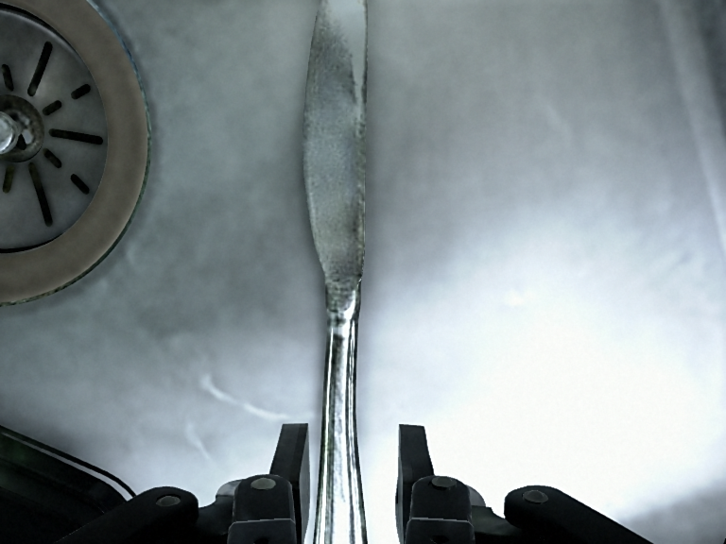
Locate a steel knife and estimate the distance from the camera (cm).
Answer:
[336,66], 24.9 cm

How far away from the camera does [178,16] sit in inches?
9.81

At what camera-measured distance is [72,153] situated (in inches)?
11.17

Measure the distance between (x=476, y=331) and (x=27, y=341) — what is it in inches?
6.03

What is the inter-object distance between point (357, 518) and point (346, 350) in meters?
0.061

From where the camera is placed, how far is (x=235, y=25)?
0.818 feet

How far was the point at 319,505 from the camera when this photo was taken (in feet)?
0.899

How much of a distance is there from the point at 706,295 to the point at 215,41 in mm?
182

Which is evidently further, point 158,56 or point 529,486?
point 158,56

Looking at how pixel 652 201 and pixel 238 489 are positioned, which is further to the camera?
pixel 652 201

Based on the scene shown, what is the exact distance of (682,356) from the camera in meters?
0.269

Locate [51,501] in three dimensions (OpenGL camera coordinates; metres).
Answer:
(-0.106, -0.078, -0.267)

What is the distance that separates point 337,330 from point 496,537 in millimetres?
114

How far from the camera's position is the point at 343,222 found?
0.257m

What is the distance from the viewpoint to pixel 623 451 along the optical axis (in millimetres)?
276

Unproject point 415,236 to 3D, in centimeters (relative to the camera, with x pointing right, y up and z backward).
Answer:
(1.7, 1.2, -26.2)

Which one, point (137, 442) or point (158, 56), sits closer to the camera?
point (158, 56)

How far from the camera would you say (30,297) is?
10.56 inches
